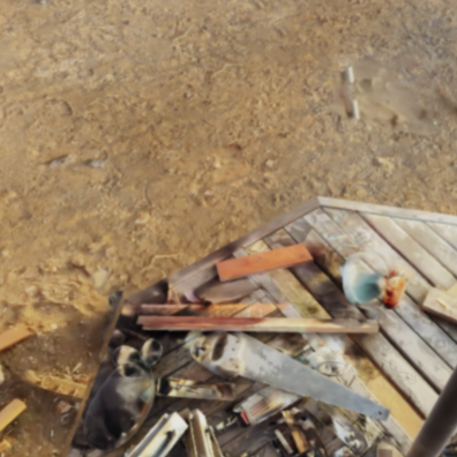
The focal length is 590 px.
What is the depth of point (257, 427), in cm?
133.3
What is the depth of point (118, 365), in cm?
136.1
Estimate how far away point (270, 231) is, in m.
1.677
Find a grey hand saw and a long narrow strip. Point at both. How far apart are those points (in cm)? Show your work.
Grey hand saw: at (241, 349), depth ~ 141.5 cm
Long narrow strip: at (189, 326), depth ~ 143.5 cm
Difference across the image ~ 13.9 cm
Depth difference = 143.5 - 141.5 = 2.0 cm
Total distance = sqrt(difference across the image**2 + depth difference**2) = sqrt(13.9**2 + 2.0**2) = 14.0 cm
